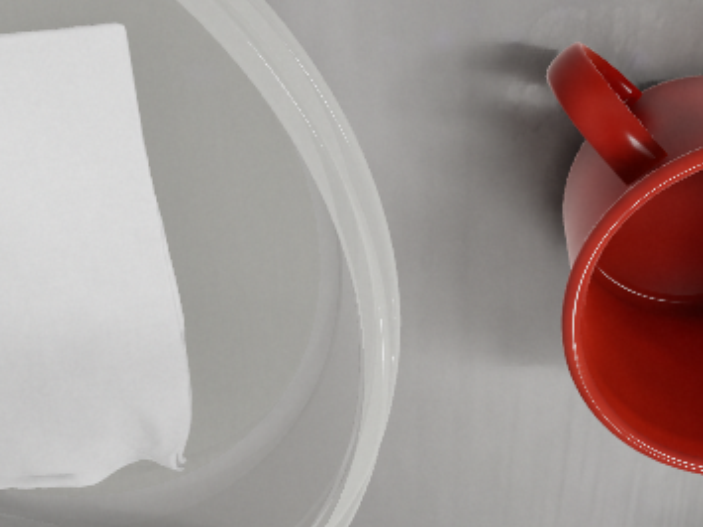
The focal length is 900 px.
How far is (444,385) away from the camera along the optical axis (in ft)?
1.046

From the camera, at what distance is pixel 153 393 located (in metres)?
0.290

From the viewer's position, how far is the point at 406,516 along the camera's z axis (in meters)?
0.347

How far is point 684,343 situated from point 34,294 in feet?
0.657

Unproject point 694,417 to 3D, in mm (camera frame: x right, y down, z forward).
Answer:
(93, 41, 237)

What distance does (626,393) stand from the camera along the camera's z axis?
0.233 metres

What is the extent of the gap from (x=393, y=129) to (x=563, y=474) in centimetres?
14.4

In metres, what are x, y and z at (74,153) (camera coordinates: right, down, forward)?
(-0.079, -0.032, 0.262)

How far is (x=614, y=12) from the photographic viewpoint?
0.842 ft

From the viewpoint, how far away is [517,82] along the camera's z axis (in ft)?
0.884

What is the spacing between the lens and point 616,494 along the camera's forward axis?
0.329 metres

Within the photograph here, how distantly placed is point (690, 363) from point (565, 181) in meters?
0.067

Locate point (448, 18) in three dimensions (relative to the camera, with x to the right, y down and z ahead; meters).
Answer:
(0.029, -0.072, 0.265)

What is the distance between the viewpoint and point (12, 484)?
304 mm

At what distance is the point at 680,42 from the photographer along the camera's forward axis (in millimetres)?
257

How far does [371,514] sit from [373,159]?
145 millimetres

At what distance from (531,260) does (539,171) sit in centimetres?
3.1
